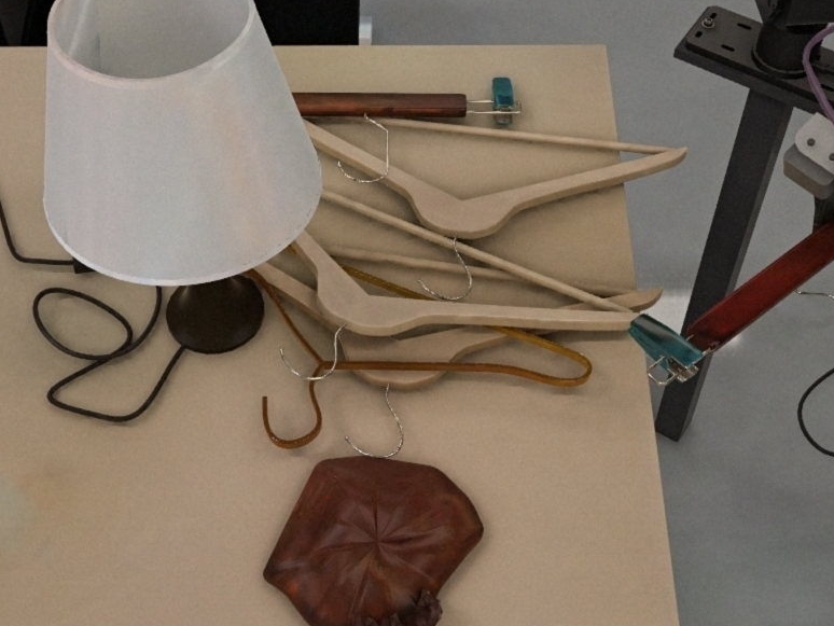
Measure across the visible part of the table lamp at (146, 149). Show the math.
Real size ~ 20.3 cm
Opposite edges: (45, 147), (316, 154)
Size in the image = sqrt((316 - 45)**2 + (154 - 147)**2) = 271 px
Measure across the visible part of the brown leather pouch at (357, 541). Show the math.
Real size ~ 13.5 cm
Opposite edges: (293, 509), (442, 585)
Size in the image = sqrt((442 - 293)**2 + (585 - 509)**2) = 167 px
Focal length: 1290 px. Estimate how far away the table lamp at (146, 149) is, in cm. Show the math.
Depth = focal length * real size / size in the image = 1290 * 20.3 / 271 = 96.6 cm
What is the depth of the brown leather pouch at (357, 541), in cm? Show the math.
Depth = focal length * real size / size in the image = 1290 * 13.5 / 167 = 104.3 cm
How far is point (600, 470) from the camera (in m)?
1.081
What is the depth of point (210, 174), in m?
0.905
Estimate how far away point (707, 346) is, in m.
1.007
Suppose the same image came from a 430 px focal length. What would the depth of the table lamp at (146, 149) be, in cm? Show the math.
Depth = focal length * real size / size in the image = 430 * 20.3 / 271 = 32.2 cm
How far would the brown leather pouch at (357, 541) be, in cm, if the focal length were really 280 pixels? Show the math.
Depth = focal length * real size / size in the image = 280 * 13.5 / 167 = 22.6 cm
